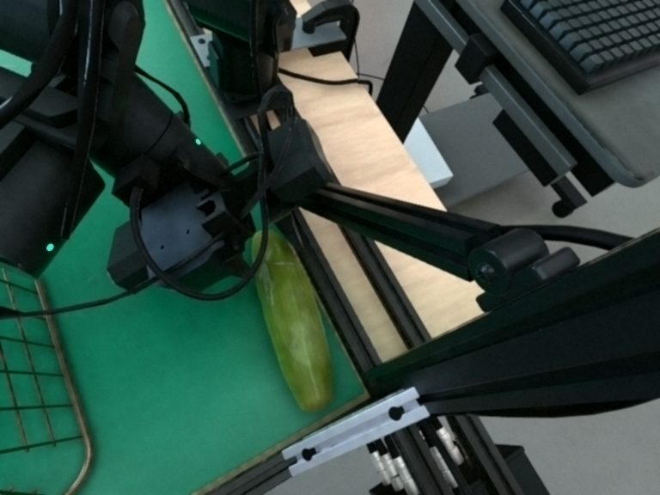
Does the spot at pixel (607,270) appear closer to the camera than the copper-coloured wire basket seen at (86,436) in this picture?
yes

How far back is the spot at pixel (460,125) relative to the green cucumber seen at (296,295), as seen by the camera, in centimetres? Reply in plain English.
The extra depth of the spot at pixel (460,125) over the green cucumber seen at (296,295) is 106.8 centimeters.

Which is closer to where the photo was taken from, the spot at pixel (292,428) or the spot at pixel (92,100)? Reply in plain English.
Measured from the camera, the closer of the spot at pixel (292,428) and the spot at pixel (92,100) is the spot at pixel (92,100).

